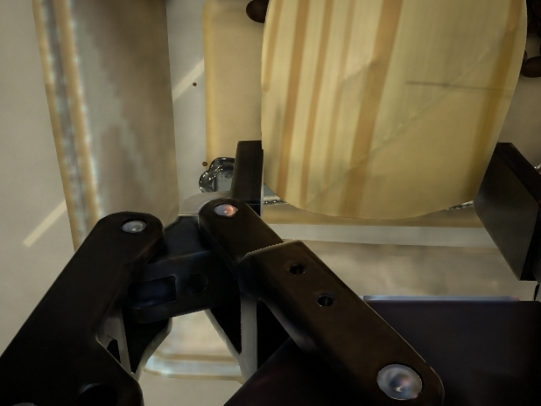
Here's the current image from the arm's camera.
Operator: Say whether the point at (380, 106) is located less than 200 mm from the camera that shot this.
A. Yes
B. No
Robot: A
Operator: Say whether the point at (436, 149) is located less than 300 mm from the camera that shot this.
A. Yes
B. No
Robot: A
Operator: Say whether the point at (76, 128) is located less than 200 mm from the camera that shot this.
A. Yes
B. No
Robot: A
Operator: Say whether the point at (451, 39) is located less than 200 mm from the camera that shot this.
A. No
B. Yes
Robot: B
